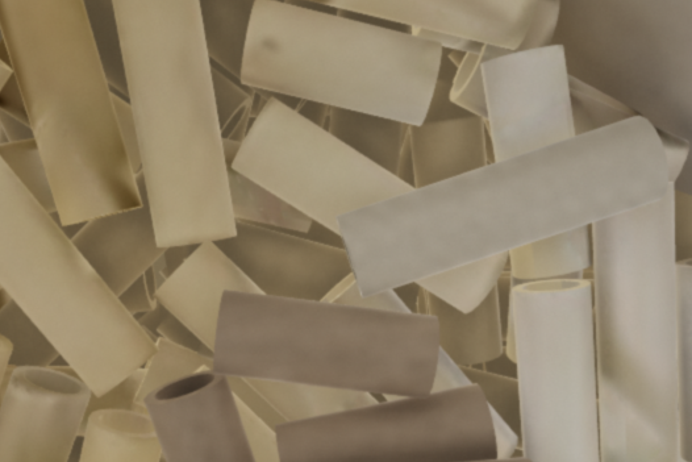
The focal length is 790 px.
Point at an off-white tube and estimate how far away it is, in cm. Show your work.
Position in the image: (392, 62)
Opposite edges: (246, 39), (435, 86)
Apparent size = sqrt((435 - 246)^2 + (86 - 39)^2) = 195 px
True size ≈ 3.8 cm
Distance = focal length * true size / apparent size = 790 * 3.8 / 195 = 15.4 cm
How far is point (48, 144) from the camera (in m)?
0.158
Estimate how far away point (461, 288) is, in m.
0.168
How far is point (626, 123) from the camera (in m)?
0.152
